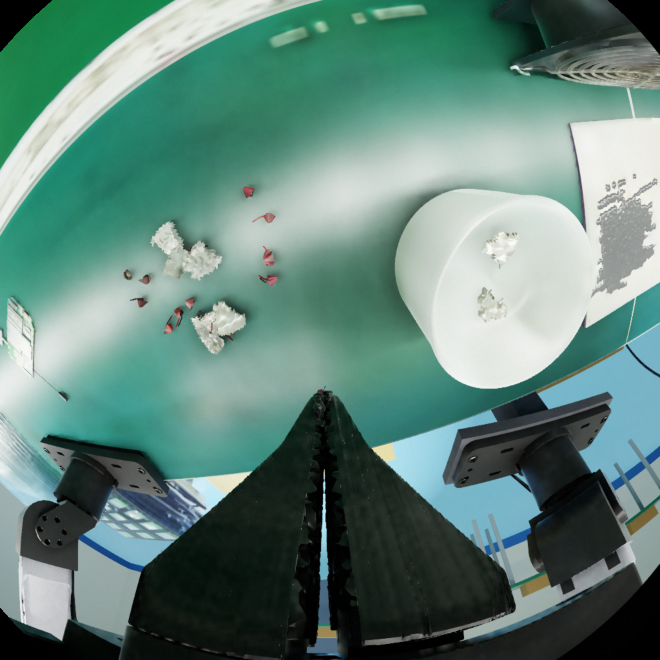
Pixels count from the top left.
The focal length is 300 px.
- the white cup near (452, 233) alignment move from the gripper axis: Right 4.5 cm and up 5.4 cm
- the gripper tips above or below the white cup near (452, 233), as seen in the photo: Below
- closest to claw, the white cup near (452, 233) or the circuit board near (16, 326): The white cup
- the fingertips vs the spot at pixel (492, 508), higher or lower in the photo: Higher
